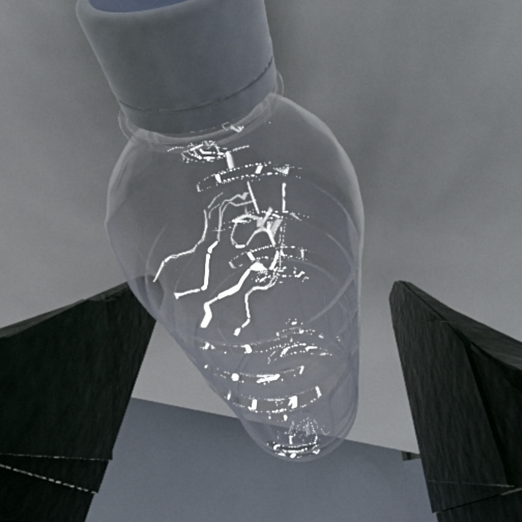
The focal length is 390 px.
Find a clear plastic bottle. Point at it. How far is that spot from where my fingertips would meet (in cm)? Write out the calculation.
Where the fingertips would meet: at (270, 269), depth ≈ 13.9 cm
Clear plastic bottle: at (289, 250), depth ≈ 7.5 cm
Ahead = object depth − fingertip depth = 7.5 − 13.9 = -6.4 cm
Right of the fingertips ≈ 0.6 cm
Down from the fingertips ≈ -0.7 cm
Total distance = √(ahead² + right² + down²) = √((-6.4)² + 0.6² + (-0.7)²) = 6.5 cm
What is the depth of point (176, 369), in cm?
28.9
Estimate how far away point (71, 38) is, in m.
0.102
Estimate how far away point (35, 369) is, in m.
0.081
